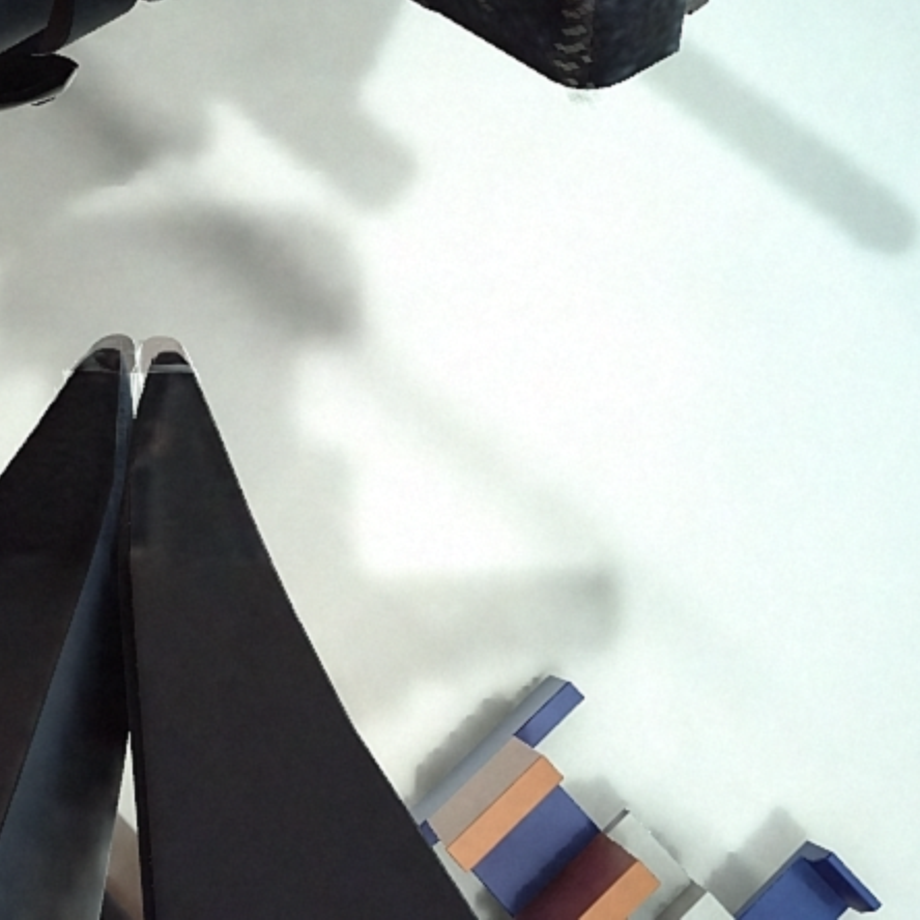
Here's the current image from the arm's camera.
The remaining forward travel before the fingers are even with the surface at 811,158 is 21.4cm.
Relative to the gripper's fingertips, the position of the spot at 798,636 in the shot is lower.
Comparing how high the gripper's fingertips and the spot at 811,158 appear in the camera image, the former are lower.
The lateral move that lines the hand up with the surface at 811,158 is 14.7cm to the right.
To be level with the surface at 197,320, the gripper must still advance 18.4cm.
